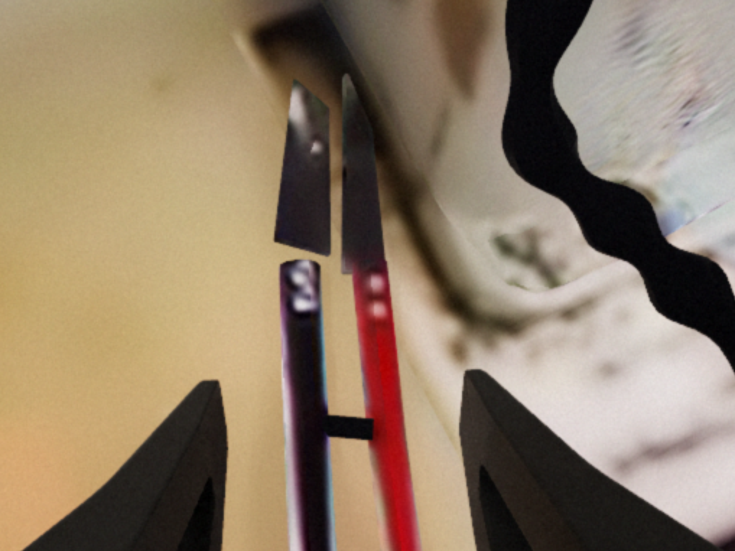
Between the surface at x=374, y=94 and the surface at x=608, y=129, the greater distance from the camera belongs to the surface at x=374, y=94.
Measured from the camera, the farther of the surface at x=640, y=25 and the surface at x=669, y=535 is the surface at x=640, y=25.
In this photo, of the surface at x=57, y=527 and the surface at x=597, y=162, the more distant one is the surface at x=597, y=162.
